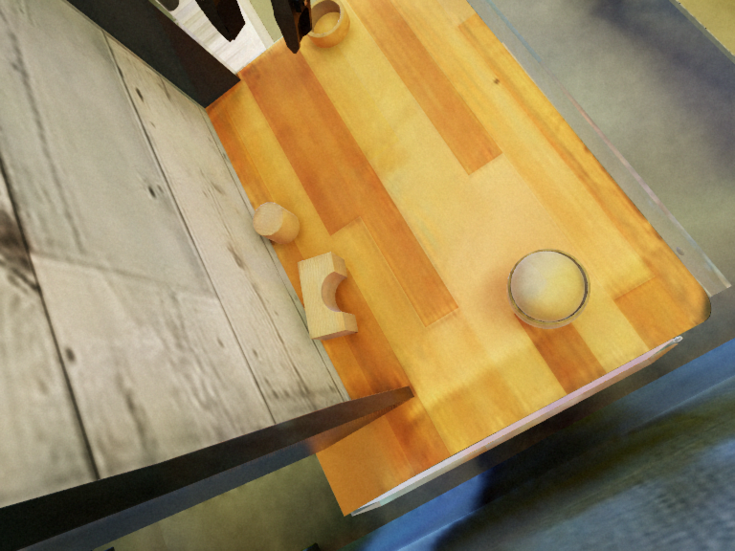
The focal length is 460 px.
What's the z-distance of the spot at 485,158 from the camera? 357 millimeters
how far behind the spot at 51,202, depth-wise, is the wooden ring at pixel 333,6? 223 millimeters
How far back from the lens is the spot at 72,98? 254 millimeters
